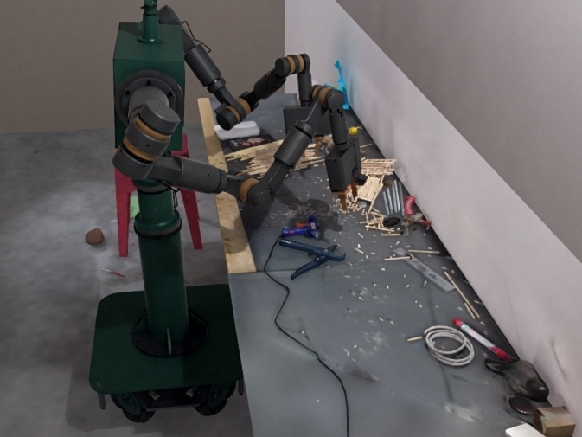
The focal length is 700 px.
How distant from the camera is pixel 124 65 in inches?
66.85

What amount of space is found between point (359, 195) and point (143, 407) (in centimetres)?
95.4

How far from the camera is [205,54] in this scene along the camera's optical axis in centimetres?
222.1

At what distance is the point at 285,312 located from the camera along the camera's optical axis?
5.682 feet

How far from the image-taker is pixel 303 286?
5.984ft

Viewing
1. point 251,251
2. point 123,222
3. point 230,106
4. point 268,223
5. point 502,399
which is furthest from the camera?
point 123,222

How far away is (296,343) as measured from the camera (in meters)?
1.634

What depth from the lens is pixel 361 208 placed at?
2.161 metres

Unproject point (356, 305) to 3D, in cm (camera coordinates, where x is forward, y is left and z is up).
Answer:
(175.8, -16.4, -21.8)

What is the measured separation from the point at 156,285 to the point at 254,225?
36.9 centimetres

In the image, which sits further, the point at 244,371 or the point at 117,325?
the point at 117,325

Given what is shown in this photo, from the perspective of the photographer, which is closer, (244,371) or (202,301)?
(244,371)

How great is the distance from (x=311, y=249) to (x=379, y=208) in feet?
1.100

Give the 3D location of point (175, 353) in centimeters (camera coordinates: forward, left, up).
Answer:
(223.7, 37.0, -43.1)

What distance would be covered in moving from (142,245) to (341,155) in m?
0.701

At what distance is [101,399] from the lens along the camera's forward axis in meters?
2.146

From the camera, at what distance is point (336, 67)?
2.955 metres
